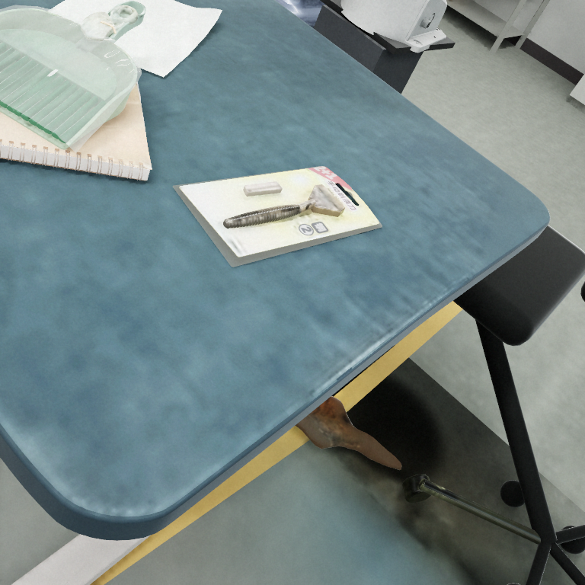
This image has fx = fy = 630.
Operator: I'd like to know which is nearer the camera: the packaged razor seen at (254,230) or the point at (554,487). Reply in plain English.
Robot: The closer one is the packaged razor seen at (254,230).
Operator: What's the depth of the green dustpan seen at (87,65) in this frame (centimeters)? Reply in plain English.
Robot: It's 56.3 cm away.
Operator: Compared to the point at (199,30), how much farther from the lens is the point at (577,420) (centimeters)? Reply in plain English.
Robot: Depth difference is 96.3 cm.
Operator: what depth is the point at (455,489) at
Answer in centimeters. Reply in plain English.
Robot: Roughly 142.3 cm from the viewpoint.
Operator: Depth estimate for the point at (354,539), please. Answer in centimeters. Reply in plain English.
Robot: About 124.2 cm.
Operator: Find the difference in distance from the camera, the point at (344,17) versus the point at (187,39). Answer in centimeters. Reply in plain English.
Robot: That's about 28.6 cm.
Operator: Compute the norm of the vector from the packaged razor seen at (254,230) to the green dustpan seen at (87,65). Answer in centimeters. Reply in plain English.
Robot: Around 21.1 cm, point to point.
